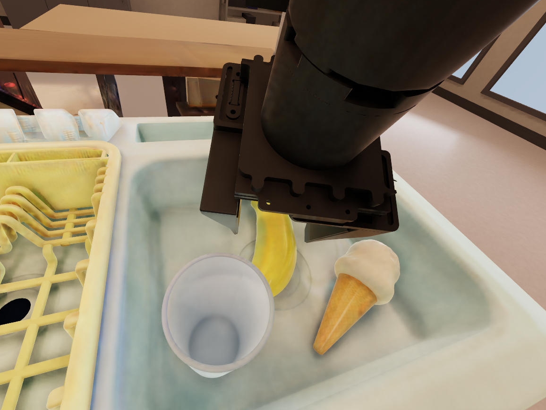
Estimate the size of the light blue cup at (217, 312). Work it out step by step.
Actual size ≈ 4.9 cm
Edges: (177, 272), (258, 353)
Apparent size = √((258 − 177)² + (353 − 272)²) = 115 px
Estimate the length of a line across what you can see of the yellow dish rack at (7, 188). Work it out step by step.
Actual size ≈ 14.5 cm
Edges: (32, 142), (32, 375)
Apparent size = 375 − 142 = 233 px
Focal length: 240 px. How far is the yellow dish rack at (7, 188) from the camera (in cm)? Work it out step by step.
Depth = focal length × actual size ÷ apparent size = 240 × 14.5 ÷ 233 = 14.9 cm
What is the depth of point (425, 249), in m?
0.174
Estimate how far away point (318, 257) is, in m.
0.209
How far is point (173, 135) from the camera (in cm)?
24.2
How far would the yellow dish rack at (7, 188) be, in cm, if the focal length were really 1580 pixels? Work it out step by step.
Depth = focal length × actual size ÷ apparent size = 1580 × 14.5 ÷ 233 = 98.3 cm
